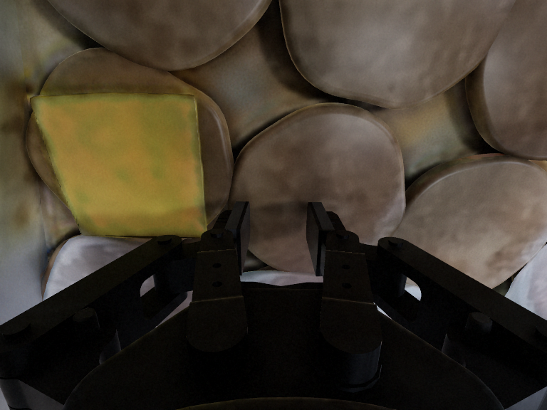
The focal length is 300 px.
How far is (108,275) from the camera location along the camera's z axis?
8.9cm

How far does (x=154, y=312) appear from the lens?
103mm

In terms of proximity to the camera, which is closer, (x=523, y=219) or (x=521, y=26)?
(x=521, y=26)

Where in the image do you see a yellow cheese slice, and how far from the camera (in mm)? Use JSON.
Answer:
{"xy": [105, 147], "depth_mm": 144}

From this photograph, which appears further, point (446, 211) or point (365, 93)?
point (446, 211)

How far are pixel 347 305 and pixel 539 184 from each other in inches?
6.50

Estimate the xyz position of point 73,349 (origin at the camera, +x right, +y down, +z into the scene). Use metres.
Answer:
(-0.049, 0.035, 0.073)

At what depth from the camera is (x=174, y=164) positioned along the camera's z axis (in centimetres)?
14.9

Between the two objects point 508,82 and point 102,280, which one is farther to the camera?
point 508,82

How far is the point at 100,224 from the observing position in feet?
0.539

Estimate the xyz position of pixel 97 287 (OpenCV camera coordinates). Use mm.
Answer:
(-49, 23, 83)

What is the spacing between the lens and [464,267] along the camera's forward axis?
190 mm

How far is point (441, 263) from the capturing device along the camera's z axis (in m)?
0.097

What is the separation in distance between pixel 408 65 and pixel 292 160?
6.7cm

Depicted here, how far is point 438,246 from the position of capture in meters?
0.182

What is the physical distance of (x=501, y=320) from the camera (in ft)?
0.238

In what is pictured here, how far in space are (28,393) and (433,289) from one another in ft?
0.343
